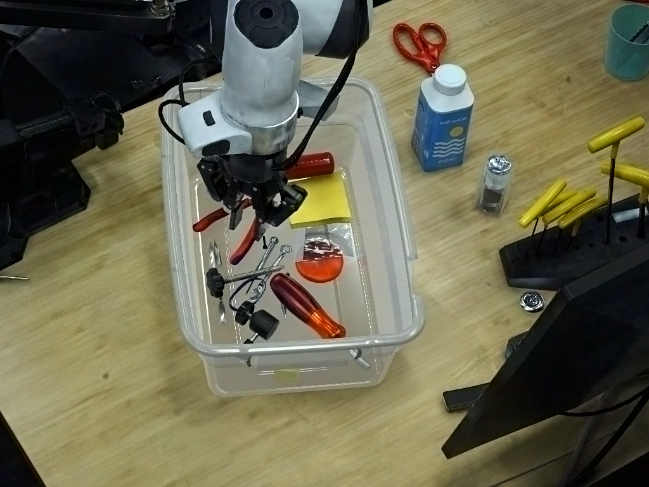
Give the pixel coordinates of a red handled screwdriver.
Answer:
(300, 301)

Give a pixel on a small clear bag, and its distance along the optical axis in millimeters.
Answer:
(313,239), 2051 millimeters

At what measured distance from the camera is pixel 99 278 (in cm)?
201.3

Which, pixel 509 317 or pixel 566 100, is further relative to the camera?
pixel 566 100

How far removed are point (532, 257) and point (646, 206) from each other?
0.524 ft

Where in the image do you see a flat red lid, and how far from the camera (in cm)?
[332, 265], 203.0 cm

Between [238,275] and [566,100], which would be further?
[566,100]

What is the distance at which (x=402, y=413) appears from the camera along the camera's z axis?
1923 mm

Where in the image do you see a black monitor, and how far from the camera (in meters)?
(598, 309), 1.476 meters

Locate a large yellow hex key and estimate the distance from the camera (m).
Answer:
(622, 170), 1.969 m

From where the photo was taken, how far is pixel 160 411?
1.91 meters

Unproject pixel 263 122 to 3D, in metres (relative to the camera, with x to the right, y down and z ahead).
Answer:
(-0.067, -0.132, 1.825)

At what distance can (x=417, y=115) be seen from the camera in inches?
83.00

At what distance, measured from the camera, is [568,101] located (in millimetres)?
2238

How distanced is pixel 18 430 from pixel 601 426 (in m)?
0.67

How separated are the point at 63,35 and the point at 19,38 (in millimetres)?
60

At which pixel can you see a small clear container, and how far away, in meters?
(493, 182), 2.058 meters

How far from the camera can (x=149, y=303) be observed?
1995 mm

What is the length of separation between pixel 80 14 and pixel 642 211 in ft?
2.37

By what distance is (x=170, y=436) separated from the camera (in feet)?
6.19

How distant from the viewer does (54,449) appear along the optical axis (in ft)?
6.12

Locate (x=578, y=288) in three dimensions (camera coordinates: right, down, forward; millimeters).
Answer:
(219, 39, 1437)

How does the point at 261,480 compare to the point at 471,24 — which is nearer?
the point at 261,480
